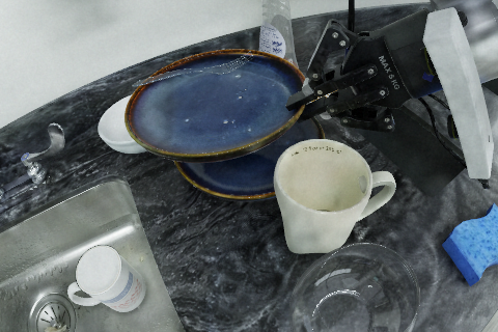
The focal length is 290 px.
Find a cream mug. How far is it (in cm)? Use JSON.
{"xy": [316, 208], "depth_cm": 35.6}
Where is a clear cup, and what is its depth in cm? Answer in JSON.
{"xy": [361, 312], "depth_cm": 26.9}
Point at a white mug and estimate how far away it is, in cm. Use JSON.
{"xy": [109, 270], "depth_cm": 37.9}
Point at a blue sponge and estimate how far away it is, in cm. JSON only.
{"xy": [496, 241], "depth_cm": 27.3}
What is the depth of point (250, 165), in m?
0.41
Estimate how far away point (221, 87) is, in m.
0.37
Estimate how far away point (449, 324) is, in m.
0.24
